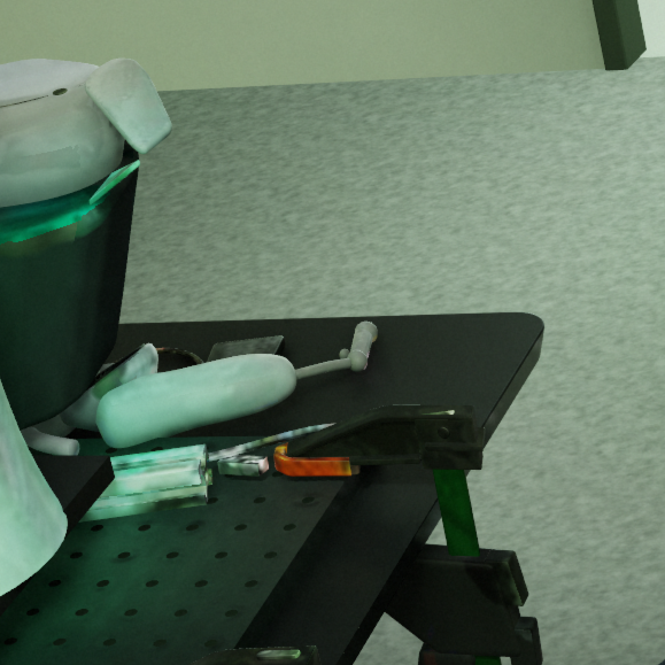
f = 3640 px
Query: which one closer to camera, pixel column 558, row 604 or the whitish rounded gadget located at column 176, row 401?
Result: The whitish rounded gadget located at column 176, row 401.
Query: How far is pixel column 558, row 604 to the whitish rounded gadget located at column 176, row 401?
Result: 1.40 metres.
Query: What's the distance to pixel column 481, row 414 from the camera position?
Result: 1.79 metres.
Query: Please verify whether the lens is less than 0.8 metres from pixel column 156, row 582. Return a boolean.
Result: False
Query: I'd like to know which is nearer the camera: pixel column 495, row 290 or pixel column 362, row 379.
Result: Pixel column 362, row 379.
